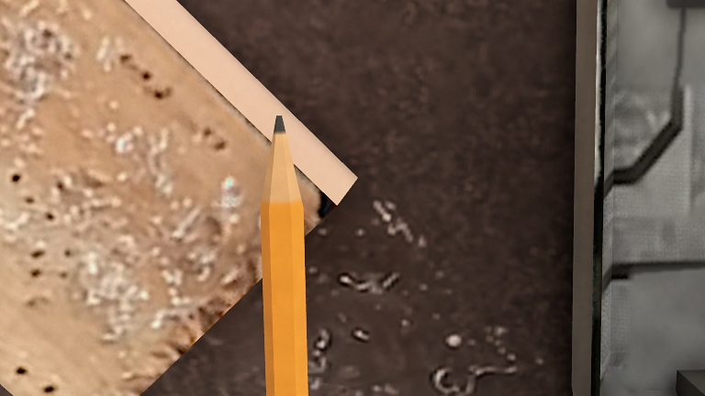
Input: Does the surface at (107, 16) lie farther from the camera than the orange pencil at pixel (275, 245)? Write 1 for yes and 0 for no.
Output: 1
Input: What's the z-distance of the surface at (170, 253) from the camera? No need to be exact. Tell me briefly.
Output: Maybe 19 centimetres.
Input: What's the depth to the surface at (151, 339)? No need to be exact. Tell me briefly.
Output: 20 centimetres from the camera.
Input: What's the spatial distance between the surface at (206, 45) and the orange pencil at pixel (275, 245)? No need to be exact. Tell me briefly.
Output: approx 11 centimetres
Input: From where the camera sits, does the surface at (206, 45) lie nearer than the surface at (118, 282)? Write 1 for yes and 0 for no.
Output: 0
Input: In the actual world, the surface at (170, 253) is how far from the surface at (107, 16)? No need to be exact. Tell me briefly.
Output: About 6 centimetres, straight-line.
